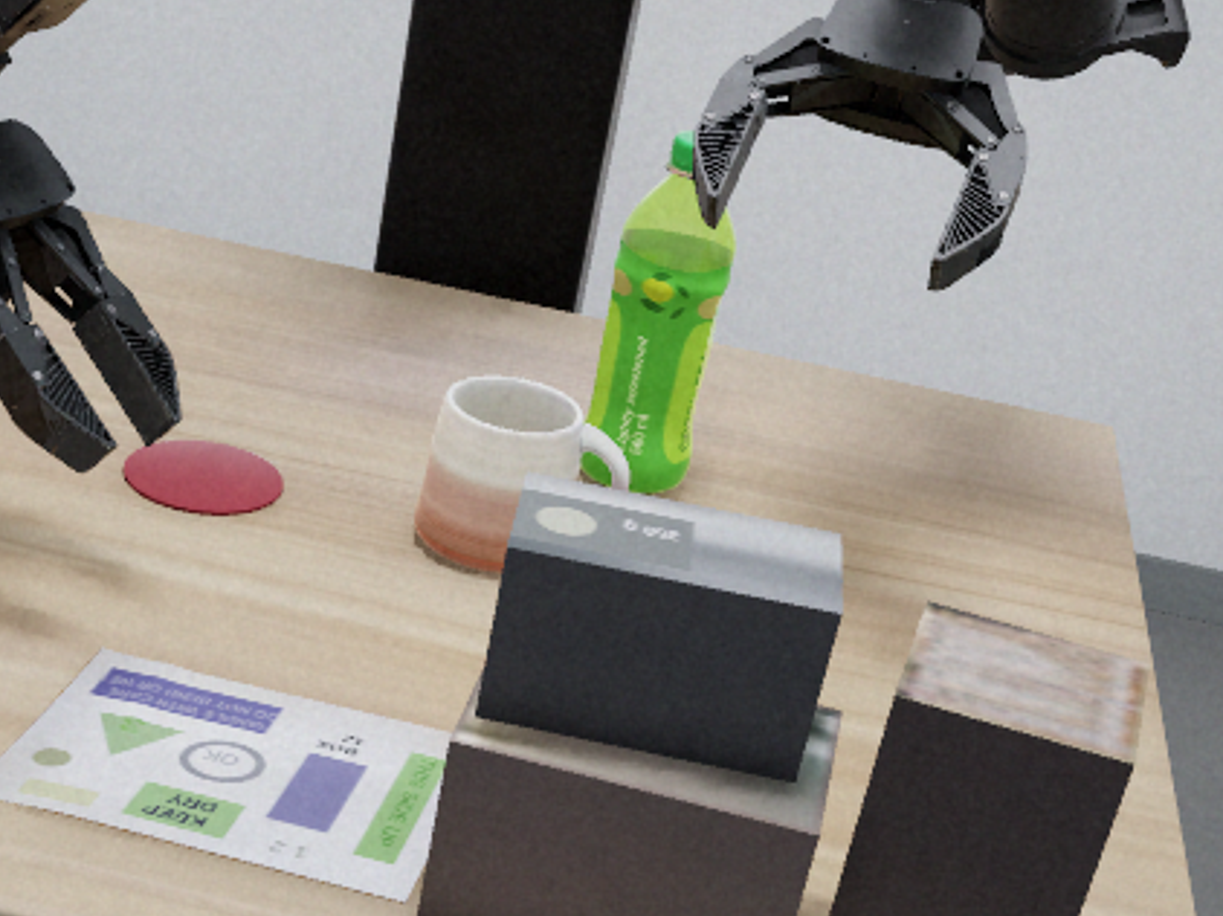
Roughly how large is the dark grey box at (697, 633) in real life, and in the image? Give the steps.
Physical span ≈ 13.1 cm
Edge pixels: (498, 594), (828, 660)
Span in the image = √((828 - 498)² + (660 - 594)²) = 337 px
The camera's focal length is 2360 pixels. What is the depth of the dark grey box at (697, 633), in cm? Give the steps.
Depth = focal length × physical span / span in the image = 2360 × 13.1 / 337 = 91.7 cm
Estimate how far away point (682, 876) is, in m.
0.94
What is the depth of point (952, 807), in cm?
91.5
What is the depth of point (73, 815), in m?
1.02
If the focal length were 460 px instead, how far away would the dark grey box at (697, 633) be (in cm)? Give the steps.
Depth = focal length × physical span / span in the image = 460 × 13.1 / 337 = 17.9 cm
